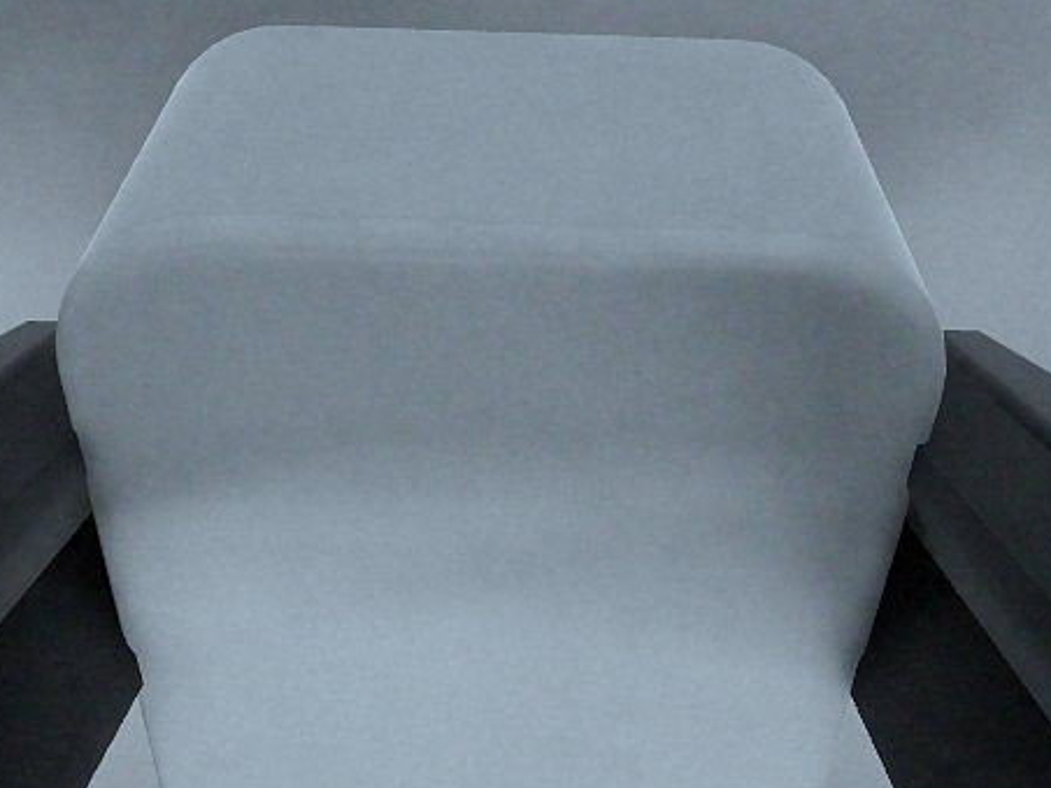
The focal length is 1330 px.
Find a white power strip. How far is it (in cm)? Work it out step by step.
Location: (389, 507)
Endpoints: (109, 577), (885, 577)
Apparent span = 885 - 109 = 776 px
Physical span ≈ 5.1 cm
Distance = focal length × physical span / apparent span = 1330 × 5.1 / 776 = 8.7 cm
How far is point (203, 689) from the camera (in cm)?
9.5
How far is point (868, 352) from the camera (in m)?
0.074
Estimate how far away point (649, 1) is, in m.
0.144
